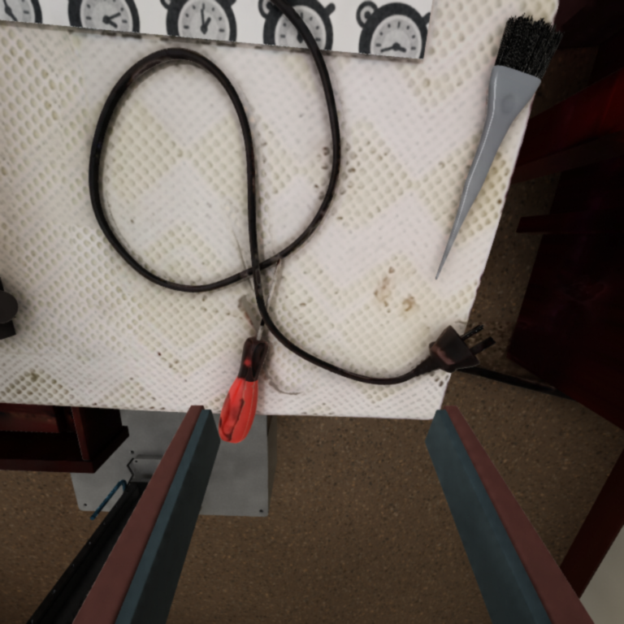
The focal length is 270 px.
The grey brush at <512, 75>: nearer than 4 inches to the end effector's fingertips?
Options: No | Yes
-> No
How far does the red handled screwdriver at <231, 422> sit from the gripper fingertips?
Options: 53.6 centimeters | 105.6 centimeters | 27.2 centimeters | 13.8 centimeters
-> 13.8 centimeters
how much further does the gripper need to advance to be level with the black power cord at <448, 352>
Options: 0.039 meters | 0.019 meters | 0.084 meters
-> 0.084 meters
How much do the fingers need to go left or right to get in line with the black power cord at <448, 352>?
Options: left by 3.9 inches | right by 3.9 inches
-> right by 3.9 inches
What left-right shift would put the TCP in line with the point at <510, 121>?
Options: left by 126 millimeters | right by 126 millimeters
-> right by 126 millimeters
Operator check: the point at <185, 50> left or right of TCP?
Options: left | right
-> left
